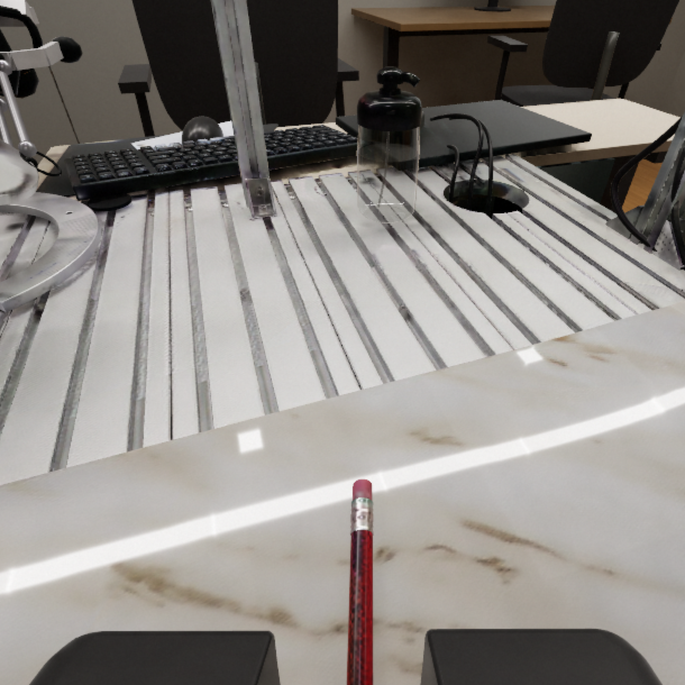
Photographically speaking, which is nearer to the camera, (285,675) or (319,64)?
(285,675)

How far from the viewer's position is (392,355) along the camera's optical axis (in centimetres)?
33.2

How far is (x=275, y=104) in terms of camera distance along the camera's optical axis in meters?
1.256

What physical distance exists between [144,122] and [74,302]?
47.91 inches

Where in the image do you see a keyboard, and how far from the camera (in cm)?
(167, 167), 57.0 cm

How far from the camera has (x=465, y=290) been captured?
1.291ft

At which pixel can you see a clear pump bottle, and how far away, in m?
(382,152), 0.441 m

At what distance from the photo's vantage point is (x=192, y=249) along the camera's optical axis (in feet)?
1.588

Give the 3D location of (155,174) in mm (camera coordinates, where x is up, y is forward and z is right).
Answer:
(198, 561, -218)

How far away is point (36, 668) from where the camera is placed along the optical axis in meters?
0.194

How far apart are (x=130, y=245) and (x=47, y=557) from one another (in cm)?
31.9

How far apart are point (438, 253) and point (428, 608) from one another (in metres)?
0.322

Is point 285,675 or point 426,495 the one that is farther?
point 426,495

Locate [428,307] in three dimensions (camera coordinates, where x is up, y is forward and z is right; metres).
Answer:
(0.029, 0.376, 0.072)

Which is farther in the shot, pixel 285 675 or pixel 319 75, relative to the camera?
pixel 319 75

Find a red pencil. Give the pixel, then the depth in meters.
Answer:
(364, 661), 0.129 meters

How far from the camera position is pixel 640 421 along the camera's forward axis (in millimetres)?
275

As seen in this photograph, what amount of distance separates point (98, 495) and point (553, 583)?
0.764 ft

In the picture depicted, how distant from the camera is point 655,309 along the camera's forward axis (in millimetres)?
370

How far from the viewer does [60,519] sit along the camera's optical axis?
0.803 ft
